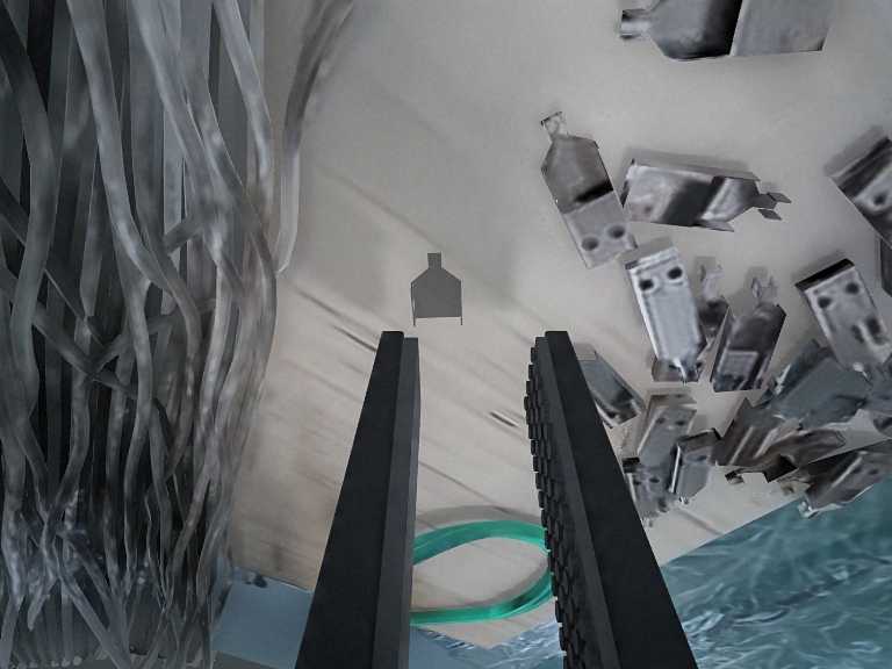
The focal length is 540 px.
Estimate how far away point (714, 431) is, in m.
0.16
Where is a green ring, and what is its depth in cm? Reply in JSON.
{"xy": [461, 537], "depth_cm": 18.9}
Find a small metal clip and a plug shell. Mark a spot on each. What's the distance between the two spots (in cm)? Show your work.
Small metal clip: at (436, 283), depth ≈ 13.3 cm
Plug shell: at (598, 198), depth ≈ 11.4 cm
Difference in the image plane ≈ 3.8 cm
Depth difference = 13.3 - 11.4 = 1.9 cm
Straight-line distance = √(difference in the image plane² + depth difference²) = √(3.8² + 1.9²) = 4.2 cm
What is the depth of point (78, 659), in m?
0.25
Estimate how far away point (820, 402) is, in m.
0.15
